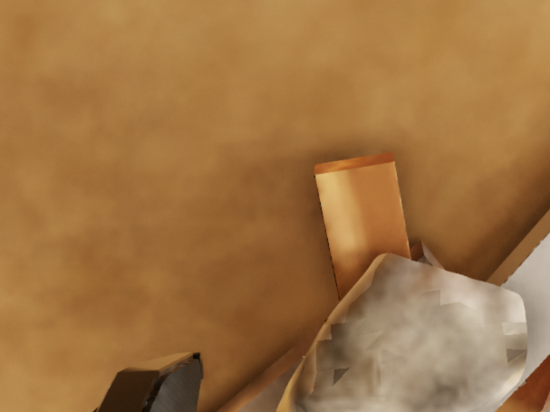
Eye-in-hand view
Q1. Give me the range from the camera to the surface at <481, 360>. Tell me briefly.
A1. The surface at <481, 360> sits about 14.8 cm away.

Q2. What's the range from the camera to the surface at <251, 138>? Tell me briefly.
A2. Roughly 18.6 cm.

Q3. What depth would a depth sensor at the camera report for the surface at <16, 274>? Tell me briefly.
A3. About 20.2 cm.

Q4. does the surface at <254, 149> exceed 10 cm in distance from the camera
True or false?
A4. true

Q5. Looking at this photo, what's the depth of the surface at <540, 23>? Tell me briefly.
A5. Its depth is about 17.2 cm.

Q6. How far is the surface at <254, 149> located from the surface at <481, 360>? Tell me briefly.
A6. ~7.1 cm

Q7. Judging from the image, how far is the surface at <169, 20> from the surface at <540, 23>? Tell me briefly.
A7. 8.0 cm

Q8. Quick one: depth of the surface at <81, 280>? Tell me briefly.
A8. The camera is 20.2 cm from the surface at <81, 280>.

